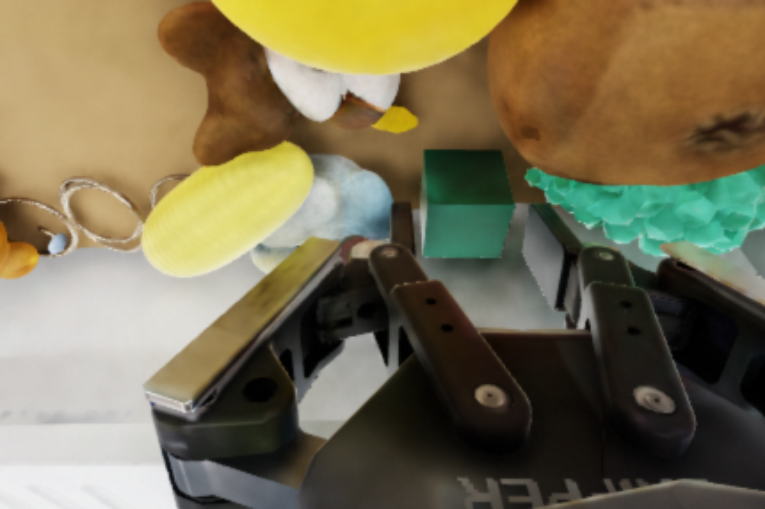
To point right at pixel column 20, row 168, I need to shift 6.7 in left and 0.7 in up.
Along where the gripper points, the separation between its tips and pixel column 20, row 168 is 0.4 in.
